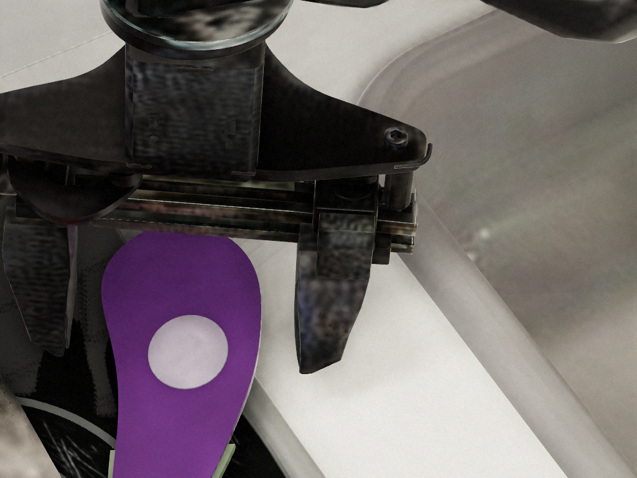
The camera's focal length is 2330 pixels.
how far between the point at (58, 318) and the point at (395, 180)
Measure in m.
roughly 0.084 metres
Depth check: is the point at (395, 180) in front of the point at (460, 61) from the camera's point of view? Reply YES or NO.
YES
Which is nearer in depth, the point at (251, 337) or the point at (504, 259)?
I'd say the point at (251, 337).
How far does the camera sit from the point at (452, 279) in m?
Close to 0.565 metres.
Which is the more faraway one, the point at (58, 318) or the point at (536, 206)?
The point at (536, 206) is farther.
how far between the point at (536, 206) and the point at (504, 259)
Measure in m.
They're about 0.021 metres apart.
